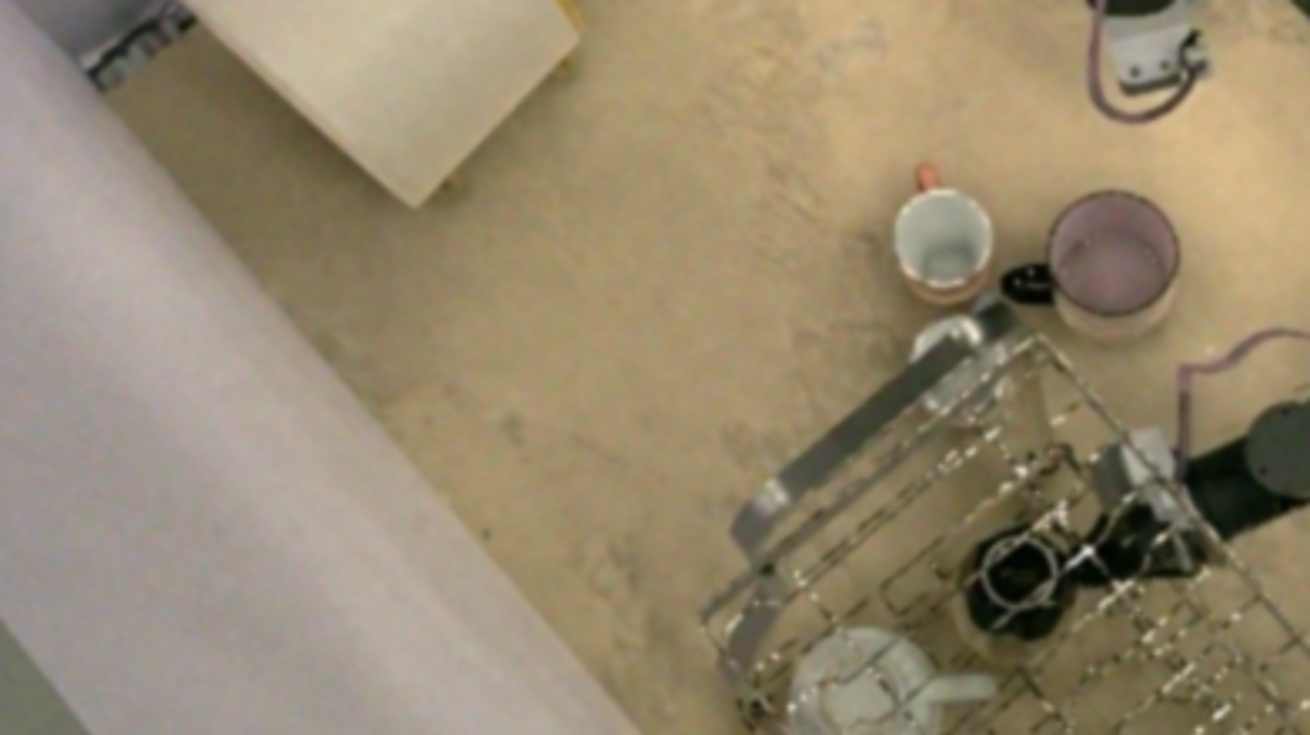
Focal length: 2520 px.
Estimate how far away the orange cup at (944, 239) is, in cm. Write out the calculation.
Real span: about 7.6 cm
Edges: (922, 295), (962, 194)
Span in pixels = sqrt((962 - 922)^2 + (295 - 194)^2) = 109 px
Depth = focal length * real span / span in pixels = 2520 * 7.6 / 109 = 175.7 cm
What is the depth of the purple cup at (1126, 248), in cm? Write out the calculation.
Real span: about 10.2 cm
Edges: (1062, 316), (1162, 211)
Span in pixels = sqrt((1162 - 1062)^2 + (316 - 211)^2) = 145 px
Depth = focal length * real span / span in pixels = 2520 * 10.2 / 145 = 177.3 cm
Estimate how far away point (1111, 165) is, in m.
1.829
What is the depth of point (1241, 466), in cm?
154.1
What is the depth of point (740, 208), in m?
1.833
